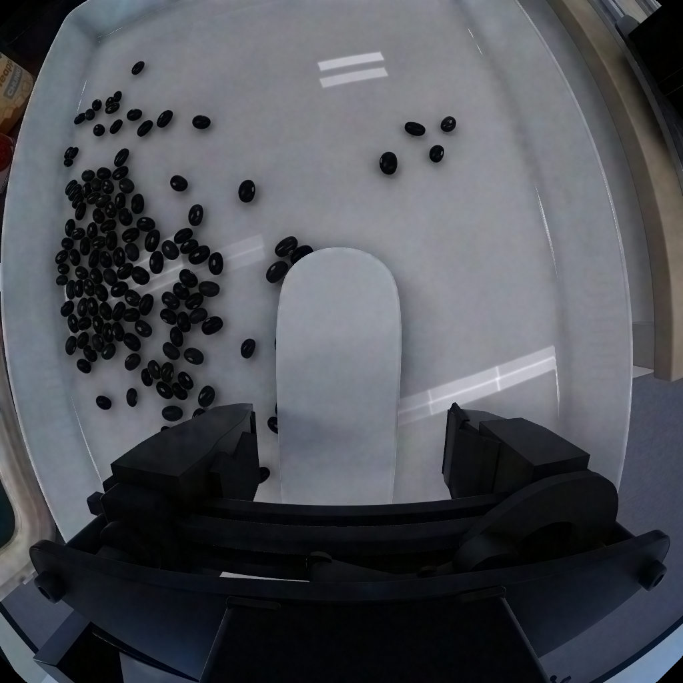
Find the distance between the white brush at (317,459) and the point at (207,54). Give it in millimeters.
Somewhere around 190 mm.

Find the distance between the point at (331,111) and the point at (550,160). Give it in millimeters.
Somewhere around 93 mm.

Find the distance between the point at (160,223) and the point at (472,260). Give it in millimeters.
Somewhere around 127 mm.

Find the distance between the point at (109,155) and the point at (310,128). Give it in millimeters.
Somewhere around 102 mm.

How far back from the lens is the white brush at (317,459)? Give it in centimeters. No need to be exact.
9 cm, roughly.

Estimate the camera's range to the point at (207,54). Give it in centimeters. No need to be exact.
Roughly 10 cm from the viewpoint.

